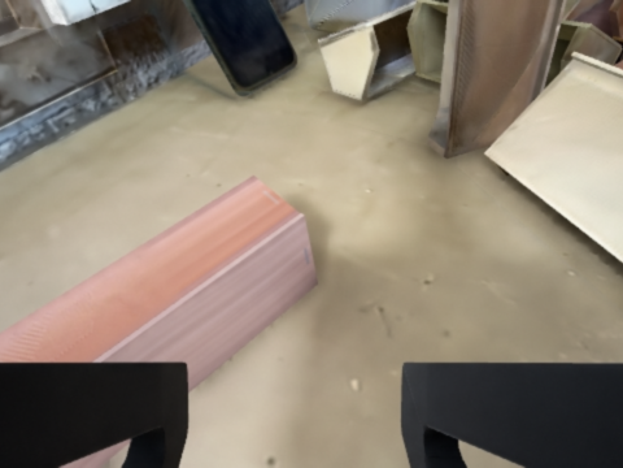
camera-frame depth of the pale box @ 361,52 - 30.4cm
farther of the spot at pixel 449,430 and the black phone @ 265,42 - the black phone @ 265,42
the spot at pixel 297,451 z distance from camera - 14.5cm
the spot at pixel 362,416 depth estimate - 15.2cm
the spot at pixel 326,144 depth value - 29.4cm
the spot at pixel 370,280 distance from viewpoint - 19.8cm
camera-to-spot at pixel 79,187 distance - 28.7cm
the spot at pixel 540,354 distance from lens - 16.1cm
